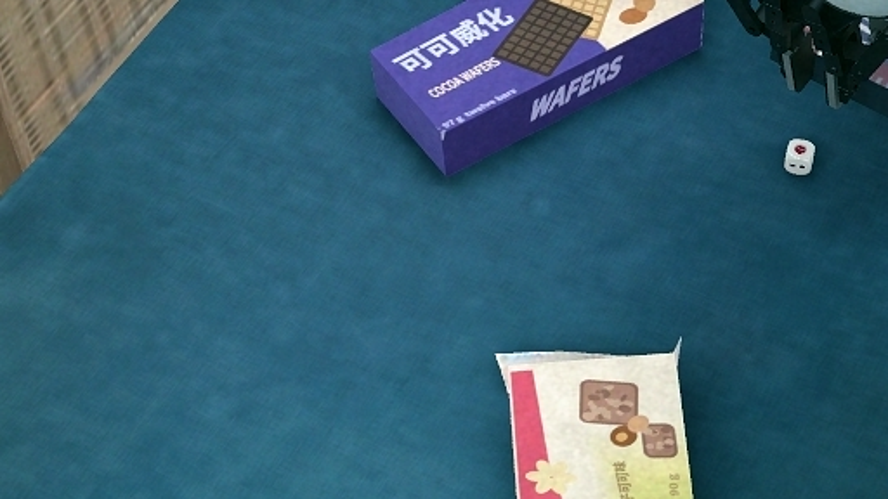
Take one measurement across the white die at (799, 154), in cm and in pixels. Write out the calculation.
Physical size ≈ 2.3 cm
Edges: (796, 173), (802, 140)
Size in the image = √((802 − 796)² + (173 − 140)²) = 34 px
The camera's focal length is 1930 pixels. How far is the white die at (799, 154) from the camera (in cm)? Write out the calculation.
Depth = focal length × physical size / size in the image = 1930 × 2.3 / 34 = 130.6 cm
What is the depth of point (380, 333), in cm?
125.8
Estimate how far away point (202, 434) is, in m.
1.221
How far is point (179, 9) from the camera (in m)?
1.450
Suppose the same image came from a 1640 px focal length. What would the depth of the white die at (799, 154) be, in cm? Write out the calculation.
Depth = focal length × physical size / size in the image = 1640 × 2.3 / 34 = 110.9 cm
